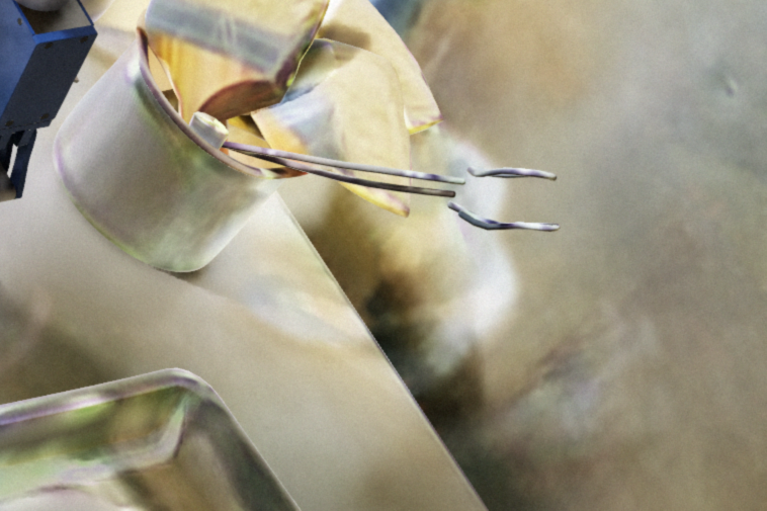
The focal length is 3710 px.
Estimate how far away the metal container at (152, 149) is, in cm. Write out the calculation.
True span: about 13.2 cm
Endpoints: (91, 87), (235, 235)
Apparent span = sqrt((235 - 91)^2 + (235 - 87)^2) = 206 px
Depth = focal length * true span / apparent span = 3710 * 13.2 / 206 = 237.7 cm
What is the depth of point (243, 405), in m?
2.316
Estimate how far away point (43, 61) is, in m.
2.012
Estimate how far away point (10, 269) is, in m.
2.265
